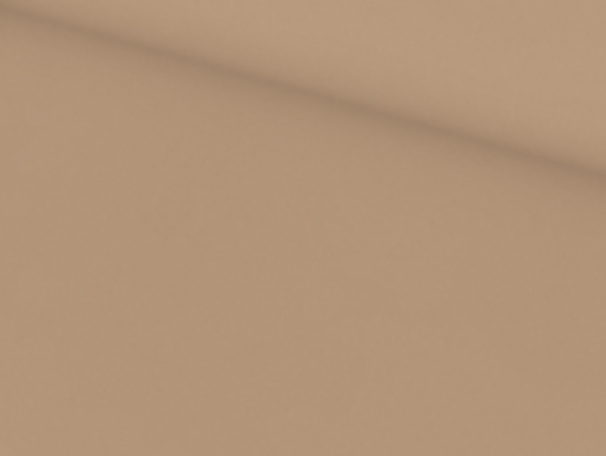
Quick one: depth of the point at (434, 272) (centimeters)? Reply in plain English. Its depth is about 30.8 cm.
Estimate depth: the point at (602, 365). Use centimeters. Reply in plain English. 29.7 cm.
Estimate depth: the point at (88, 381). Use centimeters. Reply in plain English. Depth: 26.7 cm.
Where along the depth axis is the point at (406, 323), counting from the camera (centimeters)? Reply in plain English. 29.5 cm, roughly.
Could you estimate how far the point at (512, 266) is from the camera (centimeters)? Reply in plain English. Maybe 31.4 cm.
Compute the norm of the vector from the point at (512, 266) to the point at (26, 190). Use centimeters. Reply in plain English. Around 13.7 cm.
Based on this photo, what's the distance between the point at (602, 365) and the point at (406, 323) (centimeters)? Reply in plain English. Just about 5.0 cm.
